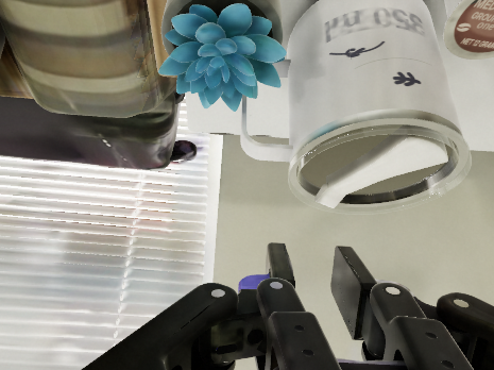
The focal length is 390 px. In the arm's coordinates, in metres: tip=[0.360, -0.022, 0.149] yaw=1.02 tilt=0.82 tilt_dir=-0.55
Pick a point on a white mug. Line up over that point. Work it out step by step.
White mug: pixel (367, 65)
Spot straight below the gripper: (295, 14)
Offset right in the picture: about 0.028 m
Offset up in the picture: about 0.023 m, after correcting for the viewing angle (in raw pixels, the point is below the landing spot)
Picture right, in the arm's axes = (cos(yaw), sin(yaw)) = (cos(1.02), sin(1.02)) = (0.523, 0.852)
Picture up, in the arm's axes = (-sin(yaw), cos(yaw)) = (-0.852, 0.523)
Move = offset right * picture right + offset up * picture up = 0.028 * (0.523, 0.852) + 0.023 * (-0.852, 0.523) = (-0.005, 0.036) m
Goal = tip + move = (0.360, -0.022) + (-0.005, 0.036) = (0.355, 0.014) m
Distance to move = sqrt((-0.005)^2 + 0.036^2) = 0.036 m
Lined up before moving (within 0.02 m)? 0.036 >= 0.02, so no
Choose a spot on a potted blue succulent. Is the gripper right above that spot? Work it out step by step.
Potted blue succulent: pixel (200, 30)
Spot straight below the gripper: (295, 14)
Offset right in the picture: about -0.050 m
Offset up in the picture: about 0.048 m, after correcting for the viewing angle (in raw pixels, the point is below the landing spot)
Picture right, in the arm's axes = (cos(yaw), sin(yaw)) = (cos(1.02), sin(1.02)) = (0.523, 0.852)
Picture up, in the arm's axes = (-sin(yaw), cos(yaw)) = (-0.852, 0.523)
Move = offset right * picture right + offset up * picture up = -0.050 * (0.523, 0.852) + 0.048 * (-0.852, 0.523) = (-0.067, -0.017) m
Goal = tip + move = (0.360, -0.022) + (-0.067, -0.017) = (0.293, -0.039) m
Distance to move = sqrt((-0.067)^2 + (-0.017)^2) = 0.069 m
Lined up (within 0.02 m)? 0.069 >= 0.02, so no
